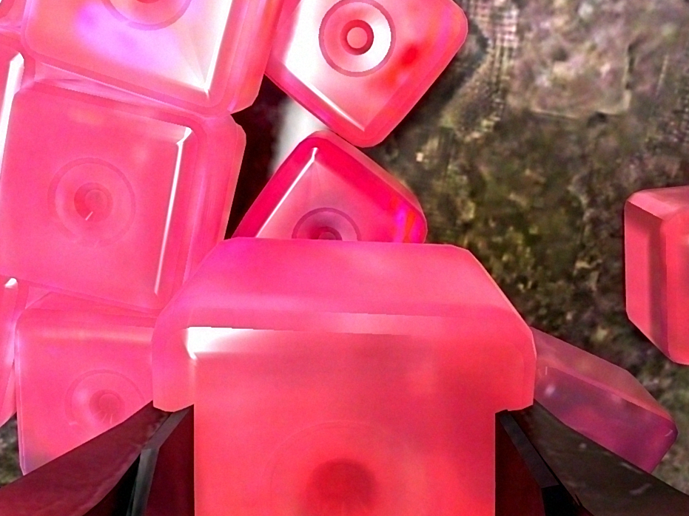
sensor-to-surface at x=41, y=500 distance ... 8 centimeters
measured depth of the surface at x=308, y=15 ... 24 centimeters
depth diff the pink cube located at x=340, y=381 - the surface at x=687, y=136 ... -19 centimeters
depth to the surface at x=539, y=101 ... 30 centimeters
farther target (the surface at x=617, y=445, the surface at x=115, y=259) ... the surface at x=617, y=445
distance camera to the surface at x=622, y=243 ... 31 centimeters
